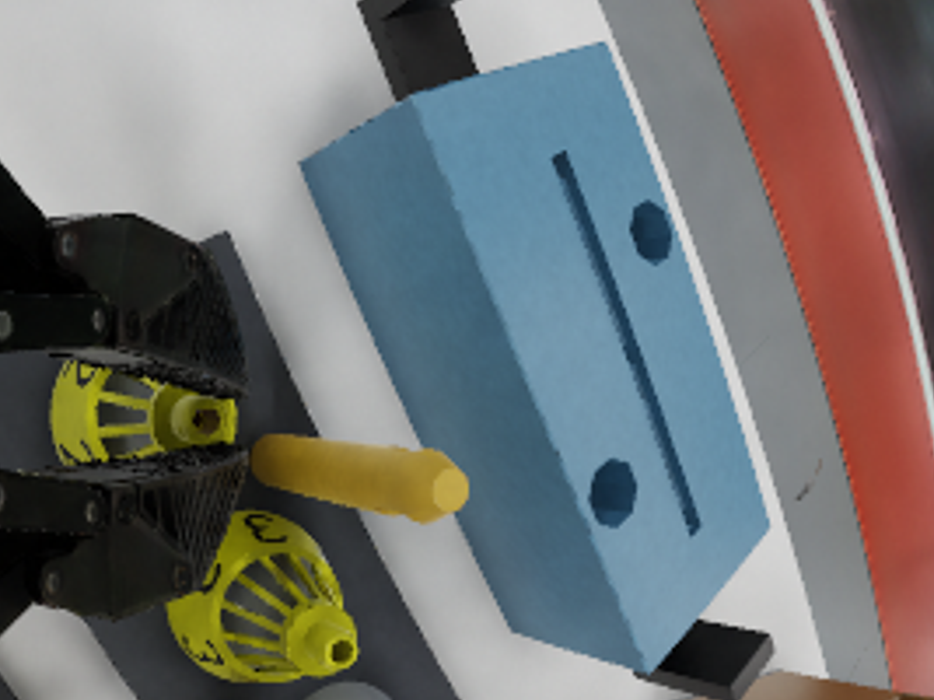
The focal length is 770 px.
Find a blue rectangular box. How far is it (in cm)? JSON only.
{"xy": [547, 201], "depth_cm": 27.8}
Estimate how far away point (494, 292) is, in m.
0.258
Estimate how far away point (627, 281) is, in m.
0.303
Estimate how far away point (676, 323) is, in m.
0.322
